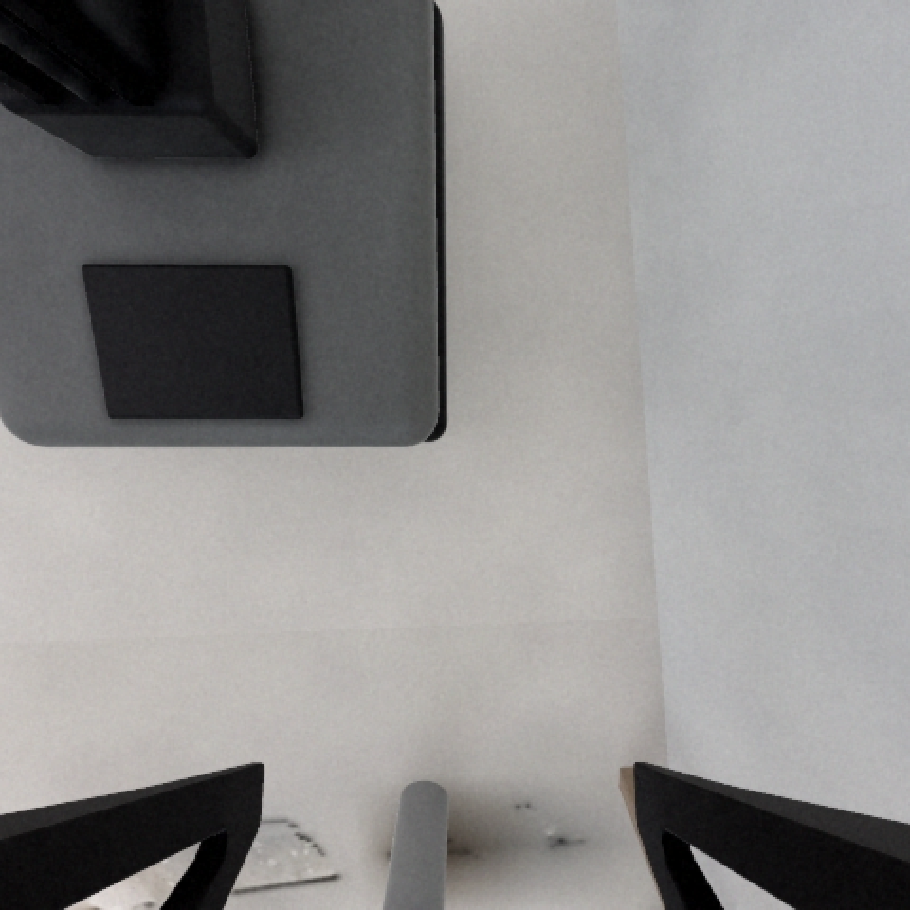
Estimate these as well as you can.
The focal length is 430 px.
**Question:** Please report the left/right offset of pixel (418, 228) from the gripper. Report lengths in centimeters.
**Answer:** left: 4.8 cm

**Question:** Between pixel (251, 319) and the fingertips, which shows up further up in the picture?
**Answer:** pixel (251, 319)

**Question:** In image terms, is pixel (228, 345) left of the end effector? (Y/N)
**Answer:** Y

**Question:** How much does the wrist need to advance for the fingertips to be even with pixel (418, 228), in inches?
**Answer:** ~10.6 in

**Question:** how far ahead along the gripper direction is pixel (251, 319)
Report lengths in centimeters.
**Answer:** ~28.3 cm

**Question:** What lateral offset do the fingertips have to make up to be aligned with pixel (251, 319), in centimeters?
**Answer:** left: 21.1 cm

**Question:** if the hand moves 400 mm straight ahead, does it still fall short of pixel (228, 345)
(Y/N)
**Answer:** N

